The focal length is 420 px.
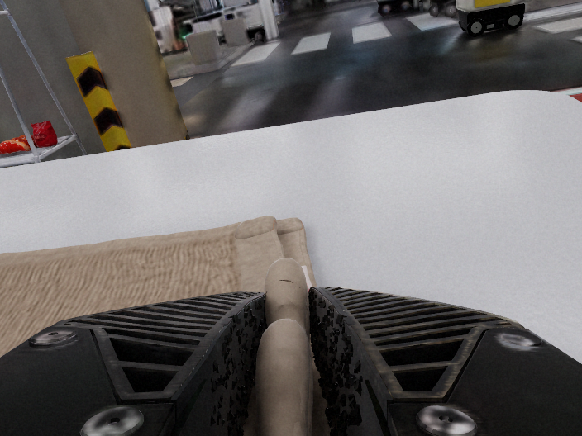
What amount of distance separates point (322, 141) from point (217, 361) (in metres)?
0.23

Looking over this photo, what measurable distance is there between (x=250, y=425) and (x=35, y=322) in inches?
3.97

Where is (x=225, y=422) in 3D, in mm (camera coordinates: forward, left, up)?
(63, 10, -30)

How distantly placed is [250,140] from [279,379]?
0.829ft

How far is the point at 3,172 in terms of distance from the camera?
1.184ft

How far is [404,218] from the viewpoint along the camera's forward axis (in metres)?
0.18

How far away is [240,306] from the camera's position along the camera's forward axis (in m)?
0.08

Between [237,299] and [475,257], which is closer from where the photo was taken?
[237,299]

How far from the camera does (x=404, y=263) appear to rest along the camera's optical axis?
0.15 m

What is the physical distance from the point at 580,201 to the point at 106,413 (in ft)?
0.59

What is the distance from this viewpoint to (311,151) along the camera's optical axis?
10.40 inches

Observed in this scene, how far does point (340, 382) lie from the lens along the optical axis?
6.8cm

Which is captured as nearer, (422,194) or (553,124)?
(422,194)

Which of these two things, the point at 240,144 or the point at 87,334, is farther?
the point at 240,144

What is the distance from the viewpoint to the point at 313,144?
0.901 feet

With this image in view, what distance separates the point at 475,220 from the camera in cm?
16.6

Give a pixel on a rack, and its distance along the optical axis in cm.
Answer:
[16,160], 173.3 cm

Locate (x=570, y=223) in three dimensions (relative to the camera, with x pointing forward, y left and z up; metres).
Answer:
(0.153, -0.102, -0.002)
